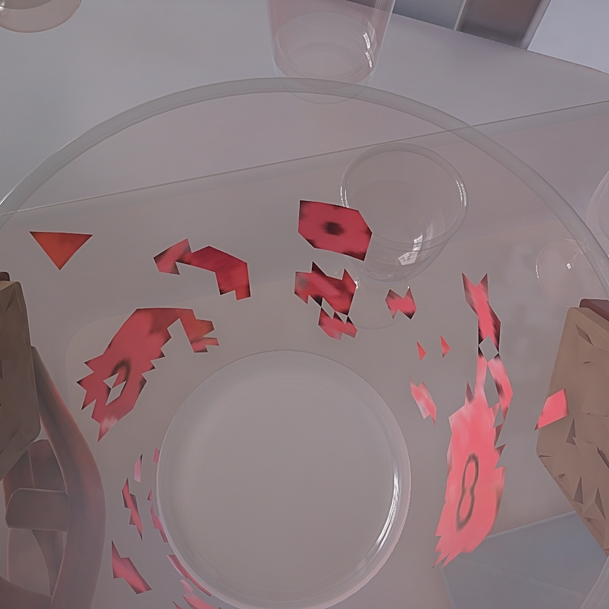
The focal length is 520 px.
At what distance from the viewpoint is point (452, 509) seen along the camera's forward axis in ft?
0.298

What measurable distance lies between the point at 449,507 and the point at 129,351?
6.3cm

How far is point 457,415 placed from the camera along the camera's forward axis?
95mm

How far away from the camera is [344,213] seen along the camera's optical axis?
0.085 meters

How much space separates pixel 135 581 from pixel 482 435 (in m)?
0.058

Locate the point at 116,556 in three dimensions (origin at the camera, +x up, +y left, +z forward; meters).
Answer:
(-0.037, 0.028, 0.077)

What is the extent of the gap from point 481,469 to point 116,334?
0.063m

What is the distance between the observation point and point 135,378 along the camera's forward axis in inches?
3.88

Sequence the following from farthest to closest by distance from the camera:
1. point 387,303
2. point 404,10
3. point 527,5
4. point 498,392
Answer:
point 404,10 → point 527,5 → point 387,303 → point 498,392

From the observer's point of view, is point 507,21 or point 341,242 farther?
point 507,21

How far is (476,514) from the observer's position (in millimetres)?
80

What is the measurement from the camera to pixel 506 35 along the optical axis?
0.200 metres

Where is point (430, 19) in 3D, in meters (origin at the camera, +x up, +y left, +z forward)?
(0.116, -0.052, 0.213)

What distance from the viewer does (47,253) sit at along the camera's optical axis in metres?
0.063

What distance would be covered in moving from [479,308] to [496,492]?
0.027 metres

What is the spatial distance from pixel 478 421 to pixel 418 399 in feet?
0.085

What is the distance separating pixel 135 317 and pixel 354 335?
0.164 ft

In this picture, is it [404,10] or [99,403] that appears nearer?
[99,403]

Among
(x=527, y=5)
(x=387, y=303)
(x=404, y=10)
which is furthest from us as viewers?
(x=404, y=10)

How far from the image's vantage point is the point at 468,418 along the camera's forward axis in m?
0.090

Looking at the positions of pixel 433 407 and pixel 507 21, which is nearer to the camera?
pixel 433 407

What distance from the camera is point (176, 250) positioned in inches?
3.36

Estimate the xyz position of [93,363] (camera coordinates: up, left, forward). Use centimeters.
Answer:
(-0.9, 3.3, 8.2)
